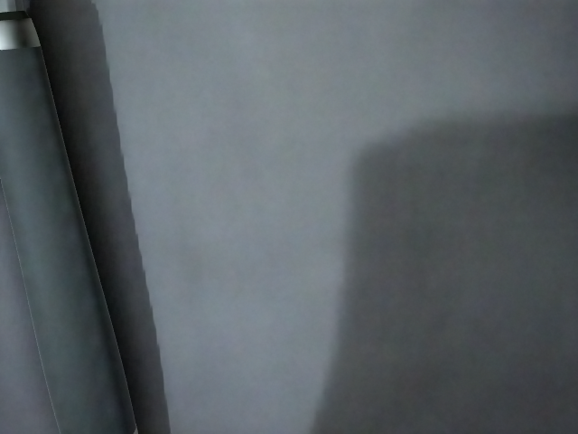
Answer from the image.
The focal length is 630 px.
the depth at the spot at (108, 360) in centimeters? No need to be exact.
12 centimeters
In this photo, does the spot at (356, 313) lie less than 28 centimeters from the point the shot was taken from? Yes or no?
Yes
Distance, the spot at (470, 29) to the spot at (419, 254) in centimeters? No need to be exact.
4 centimeters
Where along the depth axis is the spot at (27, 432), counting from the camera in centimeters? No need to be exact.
14 centimeters
